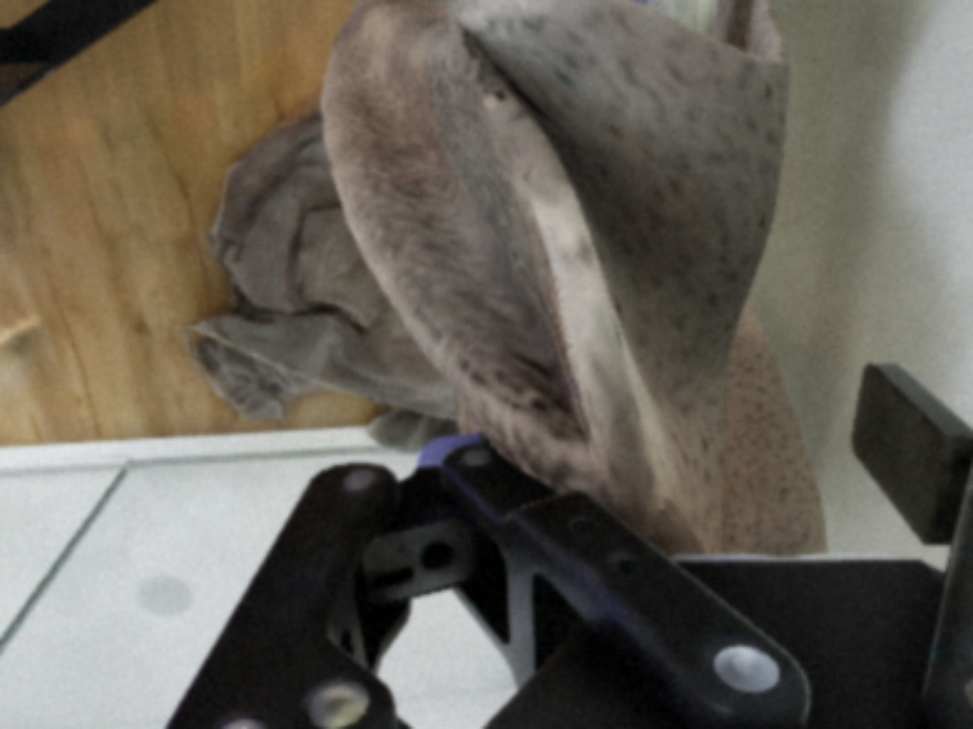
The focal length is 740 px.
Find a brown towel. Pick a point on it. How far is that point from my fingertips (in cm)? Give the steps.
Where the fingertips would meet: pixel (682, 391), depth ~ 17.1 cm
Brown towel: pixel (598, 317), depth ~ 8.9 cm
Forward = object depth - fingertip depth = 8.9 - 17.1 = -8.2 cm
Right of the fingertips ~ -2.9 cm
Down from the fingertips ~ -0.8 cm
Total distance = sqrt(forward**2 + right**2 + down**2) = sqrt((-8.2)**2 + (-2.9)**2 + (-0.8)**2) = 8.7 cm
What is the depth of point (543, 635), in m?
0.102
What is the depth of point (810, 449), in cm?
26.5
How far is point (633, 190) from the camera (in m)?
0.115
